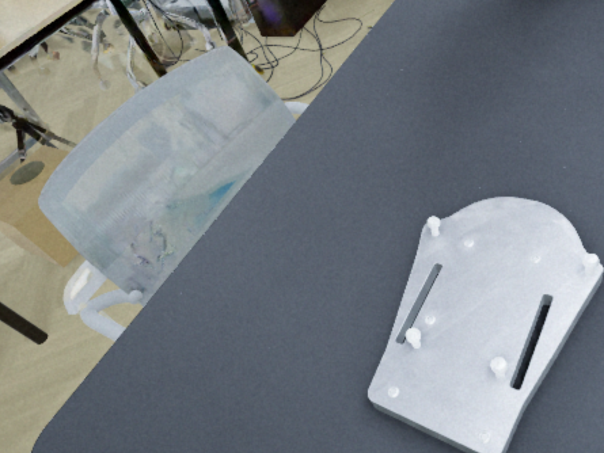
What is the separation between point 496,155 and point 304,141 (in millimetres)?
297

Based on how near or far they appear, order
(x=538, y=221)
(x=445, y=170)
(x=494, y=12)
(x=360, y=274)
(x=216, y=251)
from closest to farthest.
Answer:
(x=538, y=221)
(x=360, y=274)
(x=445, y=170)
(x=216, y=251)
(x=494, y=12)

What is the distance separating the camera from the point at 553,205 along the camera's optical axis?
20.61 inches

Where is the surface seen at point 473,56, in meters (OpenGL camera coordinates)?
(0.279, 0.278, -0.762)

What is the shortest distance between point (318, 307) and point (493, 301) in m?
0.194

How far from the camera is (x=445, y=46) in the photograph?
0.806 metres

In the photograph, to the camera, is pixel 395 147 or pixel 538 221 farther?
pixel 395 147

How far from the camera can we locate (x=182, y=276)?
65.9 centimetres

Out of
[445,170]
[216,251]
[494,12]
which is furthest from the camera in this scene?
[494,12]

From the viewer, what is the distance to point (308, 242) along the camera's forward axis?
24.37 inches

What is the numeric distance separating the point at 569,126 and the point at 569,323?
300mm

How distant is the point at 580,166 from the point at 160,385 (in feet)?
1.806

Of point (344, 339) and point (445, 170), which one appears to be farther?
point (445, 170)

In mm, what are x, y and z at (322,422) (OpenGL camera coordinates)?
(20, -188, -458)

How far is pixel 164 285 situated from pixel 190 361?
0.135 m

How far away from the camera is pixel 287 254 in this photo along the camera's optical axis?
2.029ft

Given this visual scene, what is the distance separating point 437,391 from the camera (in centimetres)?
41.7

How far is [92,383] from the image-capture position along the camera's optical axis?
0.592m

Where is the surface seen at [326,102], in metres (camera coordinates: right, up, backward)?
(0.043, 0.212, -0.817)

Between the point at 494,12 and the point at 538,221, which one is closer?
the point at 538,221

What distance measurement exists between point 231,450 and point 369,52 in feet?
2.303

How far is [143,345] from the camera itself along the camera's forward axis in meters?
0.603

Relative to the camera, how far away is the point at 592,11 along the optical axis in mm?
732
